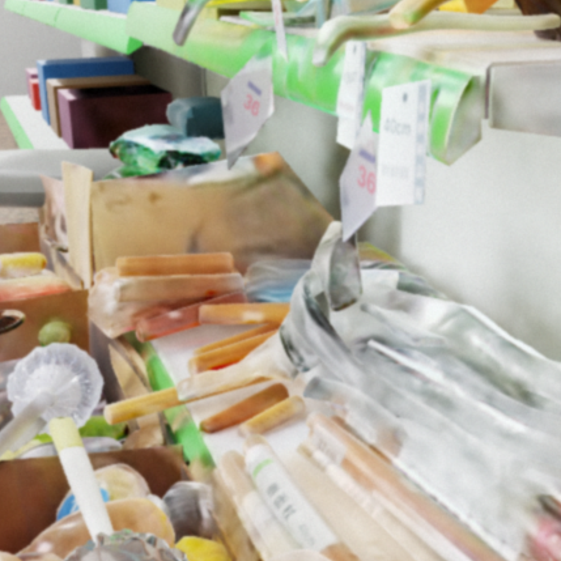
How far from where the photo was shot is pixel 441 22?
0.512 meters

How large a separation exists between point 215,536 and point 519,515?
252mm

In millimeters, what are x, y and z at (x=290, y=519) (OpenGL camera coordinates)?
(7, -167, -699)

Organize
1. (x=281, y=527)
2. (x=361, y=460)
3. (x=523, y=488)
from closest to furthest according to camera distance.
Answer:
(x=523, y=488)
(x=281, y=527)
(x=361, y=460)

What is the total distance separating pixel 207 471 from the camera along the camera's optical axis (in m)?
0.850

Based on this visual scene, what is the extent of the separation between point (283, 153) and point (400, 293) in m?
0.821

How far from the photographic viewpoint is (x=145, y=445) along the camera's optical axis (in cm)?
91.6

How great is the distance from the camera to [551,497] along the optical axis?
0.622 m

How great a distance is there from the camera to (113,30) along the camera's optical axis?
141.7 cm

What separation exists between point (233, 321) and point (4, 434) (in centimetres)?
32.7

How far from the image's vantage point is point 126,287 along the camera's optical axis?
1.102 metres

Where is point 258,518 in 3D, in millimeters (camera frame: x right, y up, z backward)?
(-16, -173, -729)

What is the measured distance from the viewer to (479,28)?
1.709 feet

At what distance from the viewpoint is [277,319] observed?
1.123m

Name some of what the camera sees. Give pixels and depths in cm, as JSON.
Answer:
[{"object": "green handled toilet brush", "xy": [50, 395], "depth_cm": 98.6}]

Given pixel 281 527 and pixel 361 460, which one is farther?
pixel 361 460

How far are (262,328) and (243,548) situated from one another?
42.7cm
